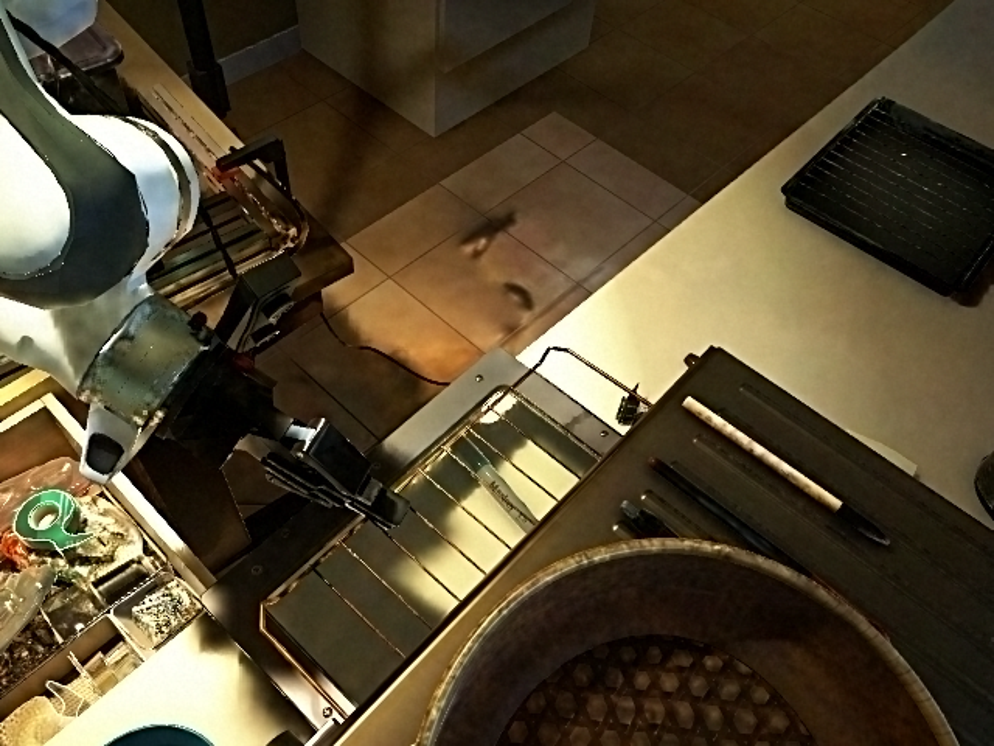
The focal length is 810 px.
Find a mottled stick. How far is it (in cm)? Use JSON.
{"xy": [702, 411], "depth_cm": 53.2}
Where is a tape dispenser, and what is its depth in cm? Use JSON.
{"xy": [38, 519], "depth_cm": 87.1}
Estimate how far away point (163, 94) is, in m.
1.264
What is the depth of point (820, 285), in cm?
97.4
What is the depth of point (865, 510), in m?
0.505
